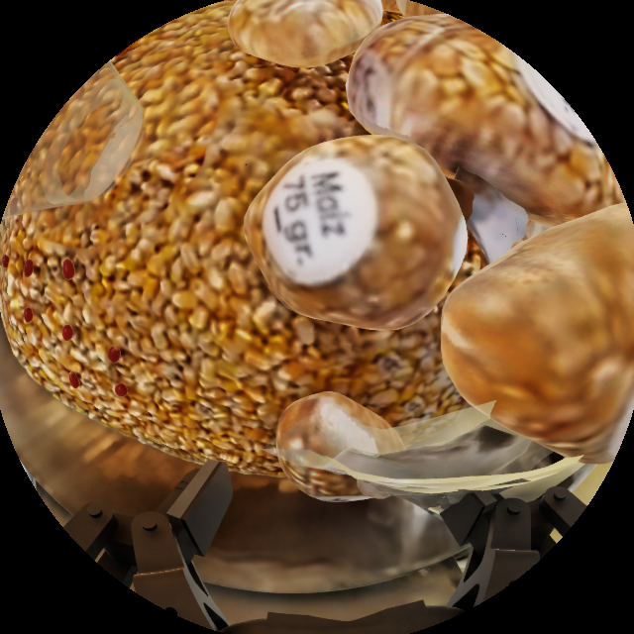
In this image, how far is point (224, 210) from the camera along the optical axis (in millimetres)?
75

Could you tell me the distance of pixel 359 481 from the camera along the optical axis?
0.065 metres

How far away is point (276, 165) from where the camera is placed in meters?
0.073

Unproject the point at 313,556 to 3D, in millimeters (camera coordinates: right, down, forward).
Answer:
(-2, 126, 72)

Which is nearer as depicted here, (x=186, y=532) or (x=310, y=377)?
(x=186, y=532)

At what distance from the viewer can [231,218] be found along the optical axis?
0.077m

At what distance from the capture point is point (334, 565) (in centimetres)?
6.6

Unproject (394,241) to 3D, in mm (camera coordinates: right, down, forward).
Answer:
(16, -16, 43)

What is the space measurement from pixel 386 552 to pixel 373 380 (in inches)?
3.77

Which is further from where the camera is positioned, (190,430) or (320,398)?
(190,430)

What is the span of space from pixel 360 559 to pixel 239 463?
9.5 cm

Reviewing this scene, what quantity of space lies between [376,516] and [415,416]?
0.063 m

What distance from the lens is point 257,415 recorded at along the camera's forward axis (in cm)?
10.8

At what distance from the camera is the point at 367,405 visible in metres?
0.107

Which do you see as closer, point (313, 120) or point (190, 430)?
point (313, 120)

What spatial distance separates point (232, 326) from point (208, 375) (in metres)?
0.029

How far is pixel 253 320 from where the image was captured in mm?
88
